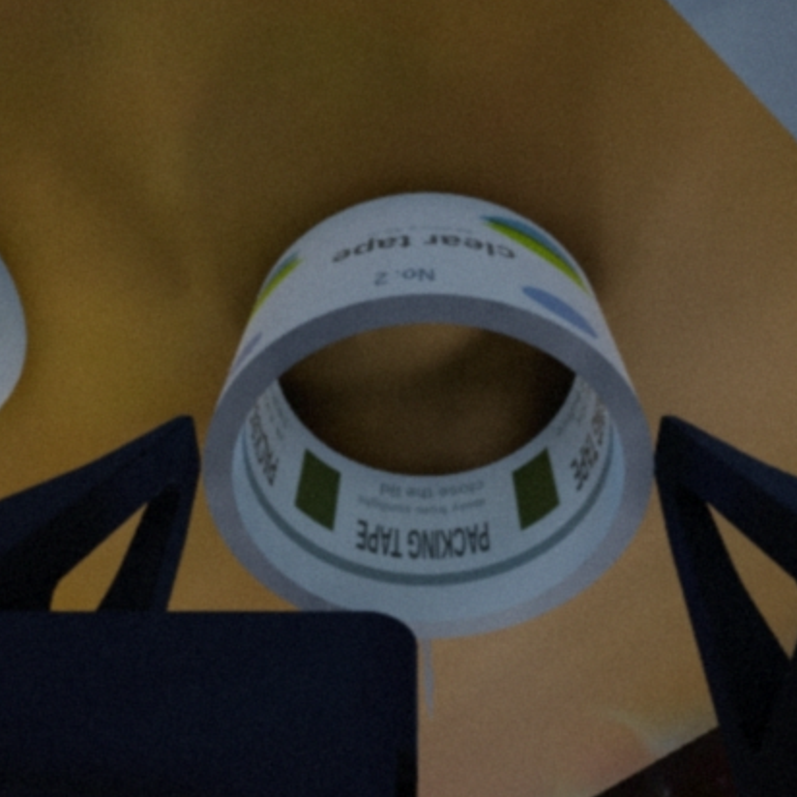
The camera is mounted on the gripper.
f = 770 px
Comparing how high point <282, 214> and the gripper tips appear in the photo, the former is higher.
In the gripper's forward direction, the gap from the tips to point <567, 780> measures 3 centimetres.
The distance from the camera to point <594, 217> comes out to 17 centimetres.
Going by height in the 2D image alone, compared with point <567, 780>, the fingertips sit higher.
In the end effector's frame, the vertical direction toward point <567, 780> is down.
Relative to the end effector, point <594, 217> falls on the right.
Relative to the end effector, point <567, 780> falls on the right.
